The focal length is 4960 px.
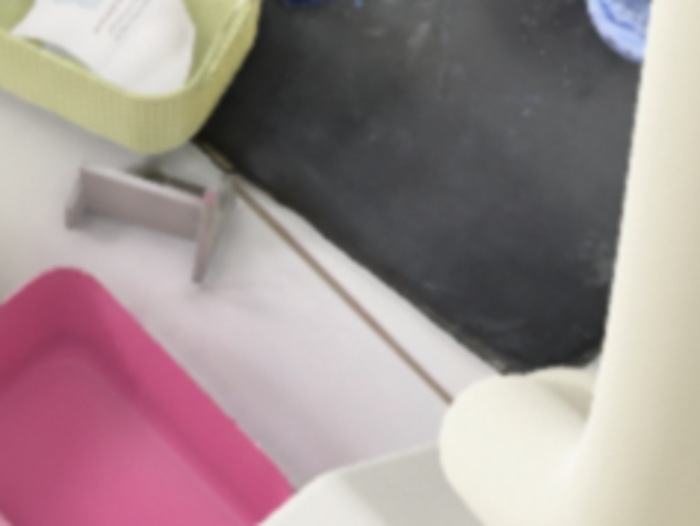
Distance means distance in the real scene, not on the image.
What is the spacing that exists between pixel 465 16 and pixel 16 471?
1.103ft

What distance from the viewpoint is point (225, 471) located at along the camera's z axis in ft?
7.886

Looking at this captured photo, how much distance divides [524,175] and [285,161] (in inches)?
4.74

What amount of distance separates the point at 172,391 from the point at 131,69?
0.181 meters

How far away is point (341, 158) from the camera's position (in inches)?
98.28

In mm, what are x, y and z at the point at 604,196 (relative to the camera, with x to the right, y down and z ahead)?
(127, -33, 2491)

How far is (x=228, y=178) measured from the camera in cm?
245.0

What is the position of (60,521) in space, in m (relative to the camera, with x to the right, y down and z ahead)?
(-0.141, 0.126, 2.412)

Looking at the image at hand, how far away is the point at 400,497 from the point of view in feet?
7.331

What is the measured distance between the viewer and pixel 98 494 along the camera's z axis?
241.8cm

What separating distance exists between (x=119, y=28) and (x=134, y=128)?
61 millimetres

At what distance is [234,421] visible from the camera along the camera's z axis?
235.2cm

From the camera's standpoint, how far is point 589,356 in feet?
8.051

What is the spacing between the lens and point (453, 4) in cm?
253.4
